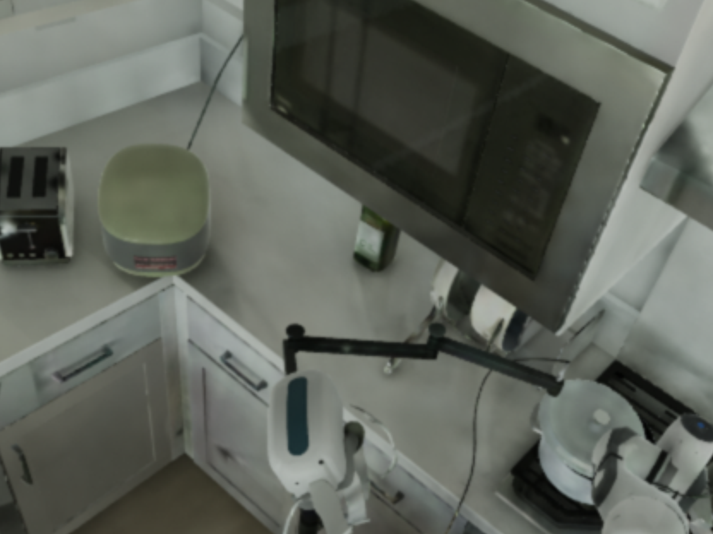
Is the camera more than 1.3 m away from the toaster @ 45,226?
Options: No | Yes
Yes
Is the camera more than 5 m away from the spot at pixel 127,286?
Options: No | Yes
No
Is the camera more than 0.94 m away from the rice cooker @ 161,202?
Options: Yes | No
Yes
Is the camera more than 5 m away from the spot at pixel 232,396?
Options: Yes | No
No
Is the camera more than 0.8 m away from the spot at pixel 281,52?
Options: Yes | No
Yes
Is the camera more than 1 m away from the spot at pixel 244,437?
Options: No | Yes
Yes
Which is nearer to the camera, would you say: the spot at pixel 653,529 or the spot at pixel 76,100?
Options: the spot at pixel 653,529 | the spot at pixel 76,100
the spot at pixel 653,529
How far are the rice cooker @ 161,202 and the toaster @ 45,226 from each other?
Options: 0.12 m | 0.26 m | 0.39 m | 0.17 m
0.26 m
